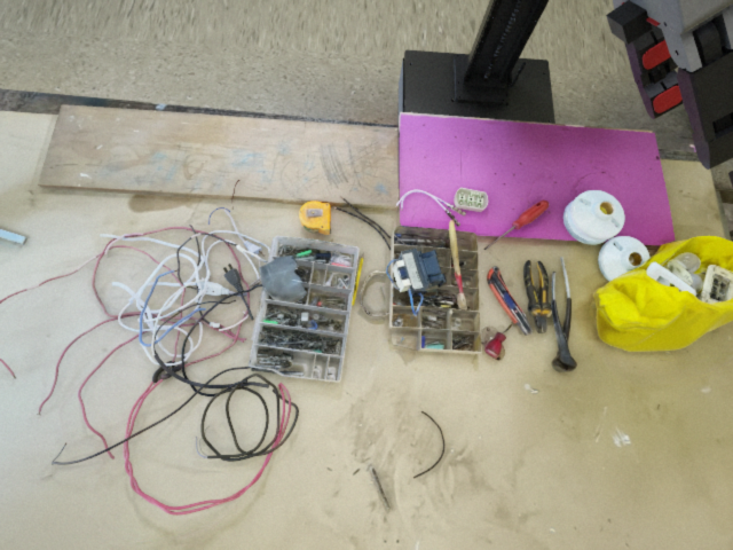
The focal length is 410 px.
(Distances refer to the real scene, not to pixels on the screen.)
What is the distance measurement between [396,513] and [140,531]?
45.6 cm

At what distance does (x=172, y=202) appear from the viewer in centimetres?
89.6

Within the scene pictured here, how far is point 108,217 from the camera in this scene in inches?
34.57

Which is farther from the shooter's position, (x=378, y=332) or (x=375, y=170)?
(x=375, y=170)

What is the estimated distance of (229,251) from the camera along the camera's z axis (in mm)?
872

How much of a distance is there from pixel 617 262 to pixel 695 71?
0.568 m

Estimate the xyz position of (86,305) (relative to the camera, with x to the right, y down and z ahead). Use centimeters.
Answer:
(-56.4, 6.1, 82.4)

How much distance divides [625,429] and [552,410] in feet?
0.493

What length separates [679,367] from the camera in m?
0.859

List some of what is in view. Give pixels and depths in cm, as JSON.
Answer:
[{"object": "tape measure", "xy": [310, 220], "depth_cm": 86.9}, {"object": "parts tray", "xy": [299, 325], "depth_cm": 82.5}, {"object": "yellow plastic bag", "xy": [627, 300], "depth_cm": 76.9}, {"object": "wooden plank", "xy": [199, 167], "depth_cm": 90.0}, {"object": "white lamp holder", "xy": [594, 209], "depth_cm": 86.3}, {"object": "pink board", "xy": [440, 156], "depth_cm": 94.5}]

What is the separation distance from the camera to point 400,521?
74.8 cm

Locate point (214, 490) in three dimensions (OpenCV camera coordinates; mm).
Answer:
(-276, 393, 745)

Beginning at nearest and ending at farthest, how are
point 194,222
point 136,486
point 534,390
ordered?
point 136,486 < point 534,390 < point 194,222

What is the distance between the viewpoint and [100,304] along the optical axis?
82.0cm

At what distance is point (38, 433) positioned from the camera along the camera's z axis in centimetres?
75.4

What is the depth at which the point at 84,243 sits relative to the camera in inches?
33.81

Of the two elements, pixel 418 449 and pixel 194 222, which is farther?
pixel 194 222

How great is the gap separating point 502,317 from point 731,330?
1.662 feet
